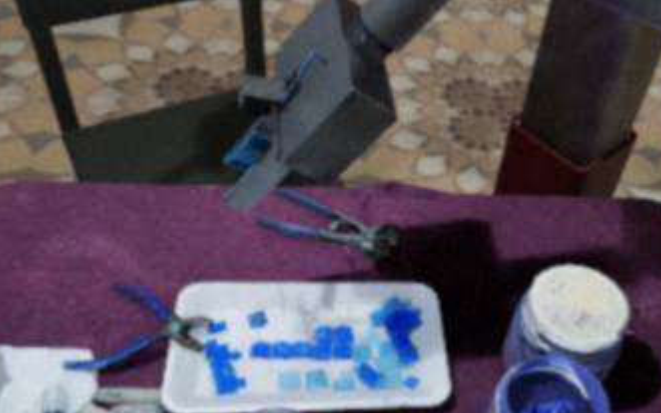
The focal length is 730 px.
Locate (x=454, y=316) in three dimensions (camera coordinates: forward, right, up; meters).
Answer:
(0.813, 0.140, -0.124)

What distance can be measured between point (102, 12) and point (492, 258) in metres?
0.92

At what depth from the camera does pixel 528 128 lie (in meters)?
1.00

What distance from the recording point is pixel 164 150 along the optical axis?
1500 millimetres

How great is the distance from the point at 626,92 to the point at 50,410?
0.73m

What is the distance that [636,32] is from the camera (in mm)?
814

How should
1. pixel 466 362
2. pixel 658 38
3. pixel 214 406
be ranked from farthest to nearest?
pixel 658 38
pixel 466 362
pixel 214 406

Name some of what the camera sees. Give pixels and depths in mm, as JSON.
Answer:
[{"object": "white foam tray", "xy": [284, 324], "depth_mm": 801}]

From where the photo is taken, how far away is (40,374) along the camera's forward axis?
29.86 inches

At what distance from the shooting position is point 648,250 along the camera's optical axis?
0.89m

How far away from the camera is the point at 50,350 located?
77.8 cm

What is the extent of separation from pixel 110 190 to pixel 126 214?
1.89 inches

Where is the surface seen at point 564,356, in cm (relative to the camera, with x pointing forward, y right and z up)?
(66.6, 22.0, -14.1)

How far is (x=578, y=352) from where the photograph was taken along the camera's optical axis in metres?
0.66

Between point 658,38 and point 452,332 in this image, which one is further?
point 658,38

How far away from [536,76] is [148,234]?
0.52m

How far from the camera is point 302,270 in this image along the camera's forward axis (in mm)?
859
